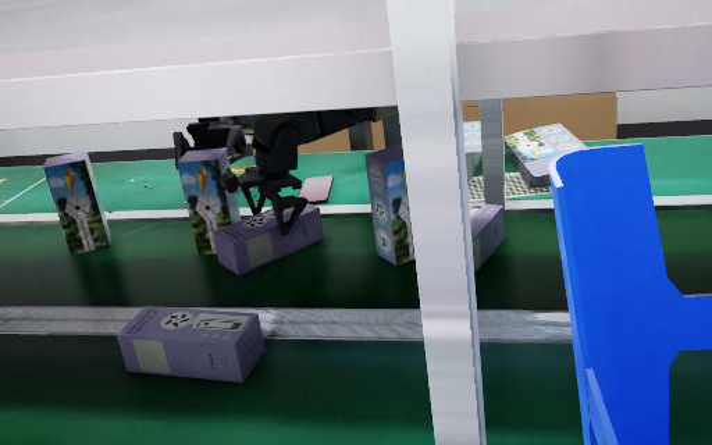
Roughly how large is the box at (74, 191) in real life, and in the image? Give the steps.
Physical size: about 19.9 cm
Endpoints: (64, 155), (90, 250)
Size in the image = sqrt((90 - 64)^2 + (250 - 155)^2) = 98 px
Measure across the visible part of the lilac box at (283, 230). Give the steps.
Physical size: about 21.0 cm
Endpoints: (217, 257), (320, 216)
Size in the image = sqrt((320 - 217)^2 + (257 - 216)^2) = 111 px
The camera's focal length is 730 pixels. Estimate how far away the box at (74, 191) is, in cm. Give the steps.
Depth = focal length * physical size / size in the image = 730 * 19.9 / 98 = 148.2 cm
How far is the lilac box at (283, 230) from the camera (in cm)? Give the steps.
Depth = focal length * physical size / size in the image = 730 * 21.0 / 111 = 138.1 cm
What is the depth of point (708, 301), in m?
0.483
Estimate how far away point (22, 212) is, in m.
1.740
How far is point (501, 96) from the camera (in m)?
0.512
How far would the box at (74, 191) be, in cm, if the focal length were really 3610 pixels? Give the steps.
Depth = focal length * physical size / size in the image = 3610 * 19.9 / 98 = 733.1 cm
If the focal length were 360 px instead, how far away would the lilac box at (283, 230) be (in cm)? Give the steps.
Depth = focal length * physical size / size in the image = 360 * 21.0 / 111 = 68.1 cm
